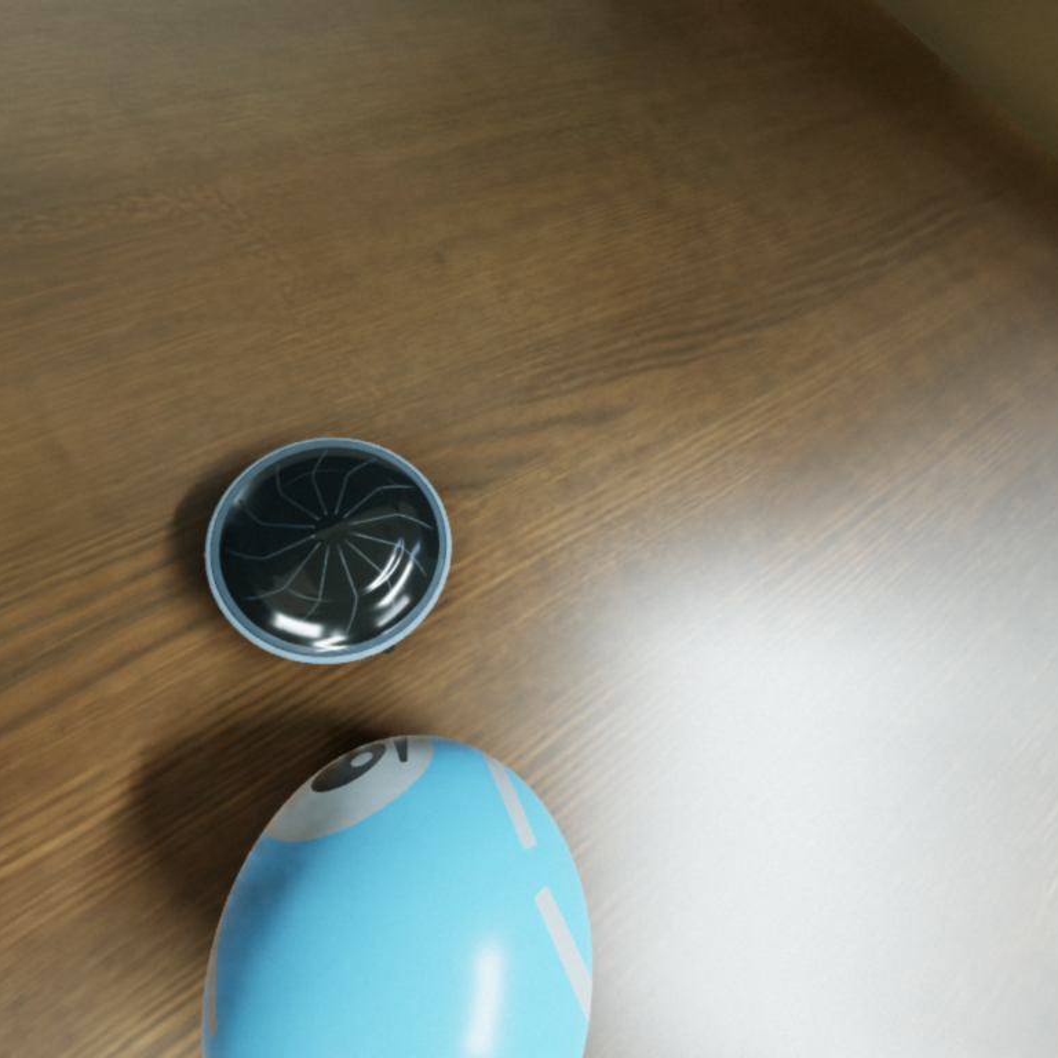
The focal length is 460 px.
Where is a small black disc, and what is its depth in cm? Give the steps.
Position in the image: (289, 546)
Edges: (205, 551), (450, 551)
Size in the image = 450 − 205 = 245 px
True size ≈ 5.2 cm
Distance = focal length × true size / size in the image = 460 × 5.2 / 245 = 9.8 cm
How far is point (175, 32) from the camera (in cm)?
18.1
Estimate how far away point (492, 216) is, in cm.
17.9
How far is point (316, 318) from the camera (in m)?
0.15
